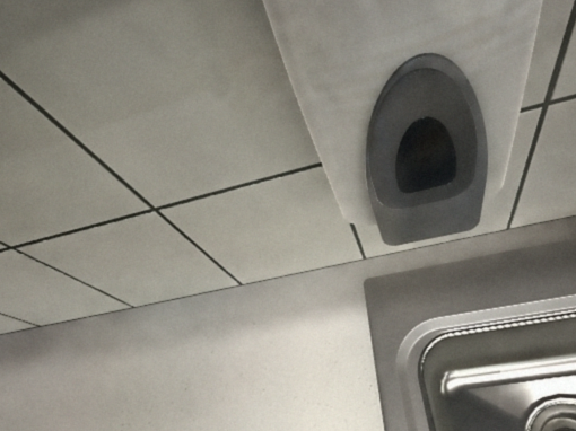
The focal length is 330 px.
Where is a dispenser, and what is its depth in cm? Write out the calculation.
Pixel: (418, 144)
Endpoints: (364, 149), (487, 149)
Size in pixels = 487 − 364 = 123 px
True size ≈ 7.4 cm
Depth = focal length × true size ÷ size in pixels = 330 × 7.4 ÷ 123 = 19.9 cm
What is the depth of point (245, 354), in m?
0.468
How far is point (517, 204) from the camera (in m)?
0.414
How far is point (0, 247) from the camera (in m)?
0.400
